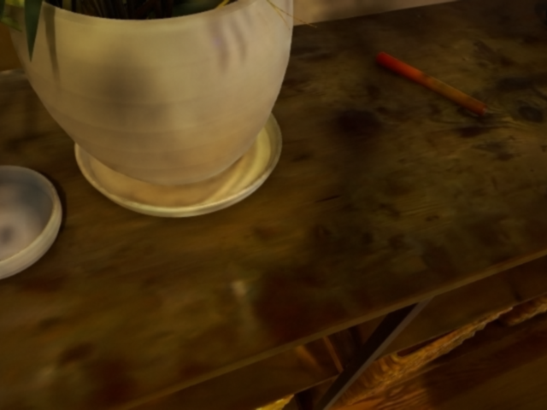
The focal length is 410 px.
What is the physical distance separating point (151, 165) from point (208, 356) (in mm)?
129

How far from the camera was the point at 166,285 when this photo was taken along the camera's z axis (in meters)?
0.289

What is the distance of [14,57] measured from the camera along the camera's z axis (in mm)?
428

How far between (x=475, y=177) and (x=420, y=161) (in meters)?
0.049

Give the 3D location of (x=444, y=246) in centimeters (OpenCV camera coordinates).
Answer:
(13.3, 3.2, 32.8)

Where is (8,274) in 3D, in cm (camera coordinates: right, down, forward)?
(-17.6, 4.6, 26.9)

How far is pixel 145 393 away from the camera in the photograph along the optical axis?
9.70 inches

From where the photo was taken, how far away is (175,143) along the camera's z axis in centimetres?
24.7

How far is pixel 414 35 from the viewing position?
50.9 centimetres

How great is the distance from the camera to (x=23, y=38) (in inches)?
8.53

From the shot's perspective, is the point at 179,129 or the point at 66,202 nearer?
the point at 179,129

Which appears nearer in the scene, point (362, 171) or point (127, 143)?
point (127, 143)

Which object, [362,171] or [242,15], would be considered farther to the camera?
[362,171]

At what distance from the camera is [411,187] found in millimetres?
362

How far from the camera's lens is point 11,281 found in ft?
0.921

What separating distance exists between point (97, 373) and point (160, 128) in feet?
0.505

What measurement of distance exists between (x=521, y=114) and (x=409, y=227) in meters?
0.206
